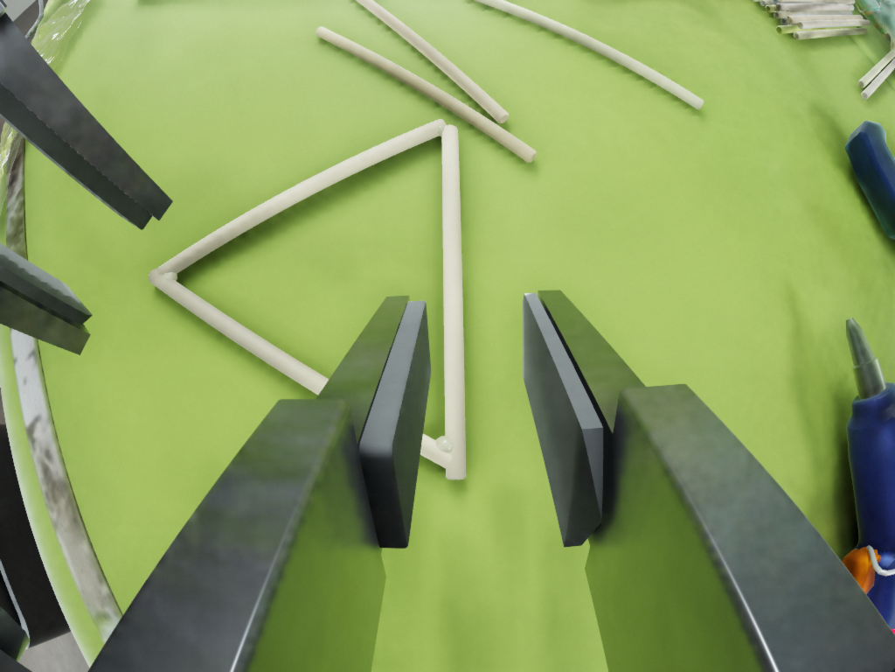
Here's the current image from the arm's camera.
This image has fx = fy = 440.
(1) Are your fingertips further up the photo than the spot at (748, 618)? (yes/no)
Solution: yes
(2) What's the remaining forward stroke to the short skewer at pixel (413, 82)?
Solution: 74 mm
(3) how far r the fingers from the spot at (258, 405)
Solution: 64 mm
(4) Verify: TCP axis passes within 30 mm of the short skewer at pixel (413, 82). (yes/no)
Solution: no
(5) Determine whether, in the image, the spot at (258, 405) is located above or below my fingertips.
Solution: below
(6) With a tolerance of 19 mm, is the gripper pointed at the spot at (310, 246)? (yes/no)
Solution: no
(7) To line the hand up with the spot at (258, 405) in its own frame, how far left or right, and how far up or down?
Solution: 55 mm left, 28 mm down
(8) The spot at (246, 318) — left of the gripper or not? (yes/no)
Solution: yes
